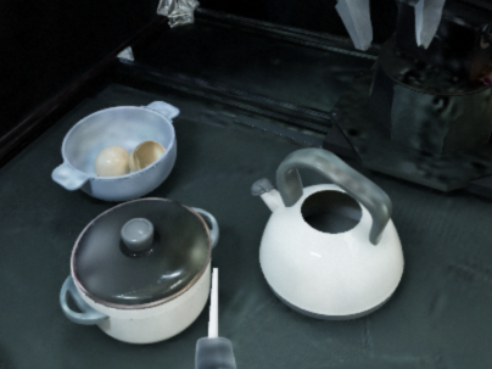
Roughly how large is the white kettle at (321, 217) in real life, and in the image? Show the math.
Real size ≈ 14.4 cm
Edges: (306, 148), (345, 320)
Size in the image = √((345 − 306)² + (320 − 148)²) = 176 px
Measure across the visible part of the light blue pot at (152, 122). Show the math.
Real size ≈ 12.1 cm
Edges: (62, 145), (176, 154)
Size in the image = √((176 − 62)² + (154 − 145)²) = 114 px
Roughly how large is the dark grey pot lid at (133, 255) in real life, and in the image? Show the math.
Real size ≈ 11.7 cm
Edges: (73, 276), (209, 231)
Size in the image = √((209 − 73)² + (276 − 231)²) = 143 px
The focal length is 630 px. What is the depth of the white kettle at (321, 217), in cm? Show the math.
Depth = focal length × real size / size in the image = 630 × 14.4 / 176 = 51.5 cm
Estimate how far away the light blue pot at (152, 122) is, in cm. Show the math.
Depth = focal length × real size / size in the image = 630 × 12.1 / 114 = 66.9 cm
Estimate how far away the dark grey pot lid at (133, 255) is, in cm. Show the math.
Depth = focal length × real size / size in the image = 630 × 11.7 / 143 = 51.5 cm
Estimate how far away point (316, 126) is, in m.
0.73
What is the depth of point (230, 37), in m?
0.93
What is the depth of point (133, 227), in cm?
51.3
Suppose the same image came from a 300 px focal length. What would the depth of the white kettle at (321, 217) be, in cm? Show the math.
Depth = focal length × real size / size in the image = 300 × 14.4 / 176 = 24.5 cm
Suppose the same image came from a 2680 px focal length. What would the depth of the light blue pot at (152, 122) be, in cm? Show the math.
Depth = focal length × real size / size in the image = 2680 × 12.1 / 114 = 284.5 cm
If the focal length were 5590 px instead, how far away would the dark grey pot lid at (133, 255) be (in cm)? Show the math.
Depth = focal length × real size / size in the image = 5590 × 11.7 / 143 = 457.4 cm
